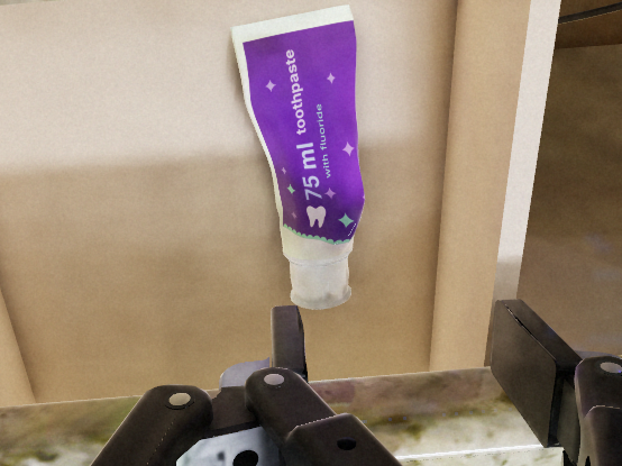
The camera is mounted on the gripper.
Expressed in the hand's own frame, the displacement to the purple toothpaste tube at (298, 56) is 2 cm to the left, 7 cm up and 13 cm forward.
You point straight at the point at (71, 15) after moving 12 cm to the left and 8 cm up.
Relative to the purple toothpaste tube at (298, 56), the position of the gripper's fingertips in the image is lower.
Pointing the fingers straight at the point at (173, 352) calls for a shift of 9 cm to the left and 9 cm down.
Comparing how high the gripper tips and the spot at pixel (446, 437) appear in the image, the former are higher.
